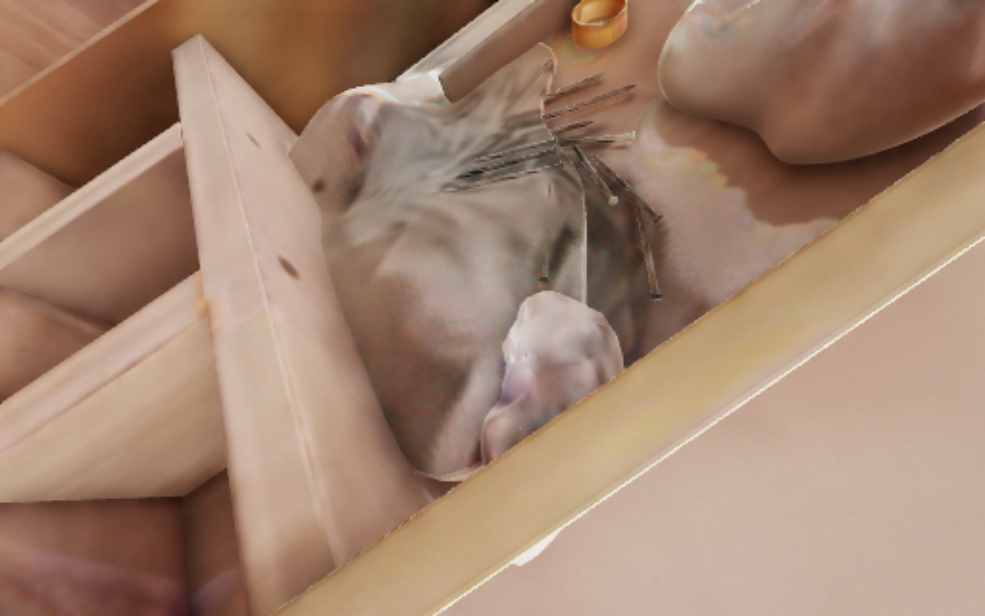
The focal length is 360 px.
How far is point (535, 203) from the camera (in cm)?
13.5
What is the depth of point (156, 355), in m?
0.09
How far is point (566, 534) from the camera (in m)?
0.12
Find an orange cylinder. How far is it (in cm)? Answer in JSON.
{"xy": [589, 16], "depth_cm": 20.2}
